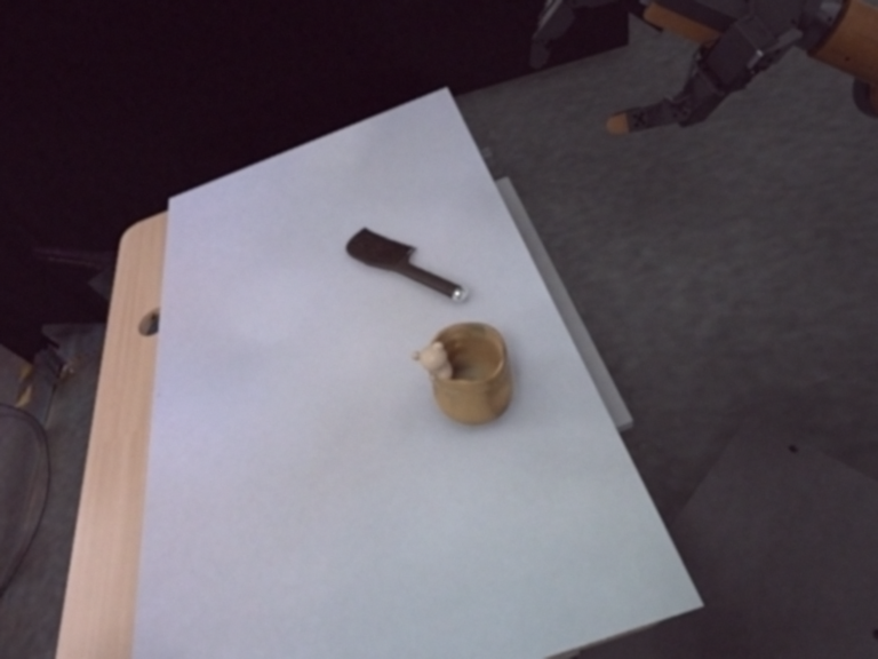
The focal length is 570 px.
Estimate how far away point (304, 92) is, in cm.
172.7
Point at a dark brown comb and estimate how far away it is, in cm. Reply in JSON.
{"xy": [362, 252], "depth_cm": 75.4}
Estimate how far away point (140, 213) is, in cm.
179.4
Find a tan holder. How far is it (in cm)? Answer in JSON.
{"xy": [467, 396], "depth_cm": 53.9}
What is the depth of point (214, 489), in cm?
61.6
